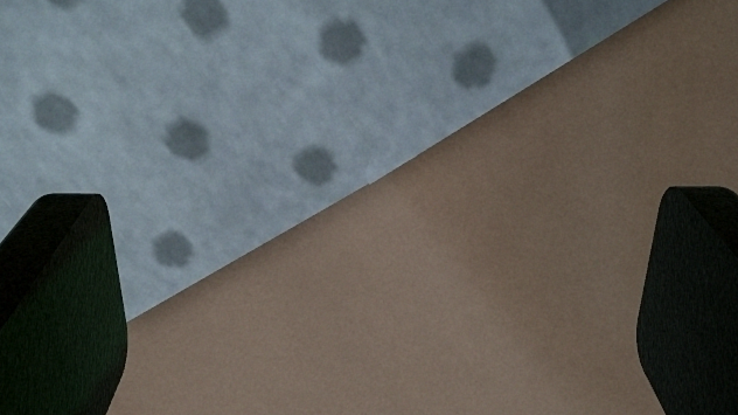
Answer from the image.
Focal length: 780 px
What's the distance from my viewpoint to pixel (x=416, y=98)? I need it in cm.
15.1 cm.
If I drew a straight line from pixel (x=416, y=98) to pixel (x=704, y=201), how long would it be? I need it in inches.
3.2 in.
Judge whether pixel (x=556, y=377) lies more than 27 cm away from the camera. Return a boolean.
False
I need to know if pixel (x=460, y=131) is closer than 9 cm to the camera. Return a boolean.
False
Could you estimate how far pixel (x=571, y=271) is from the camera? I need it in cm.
18.3 cm.
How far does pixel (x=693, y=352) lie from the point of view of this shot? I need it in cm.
7.4 cm.
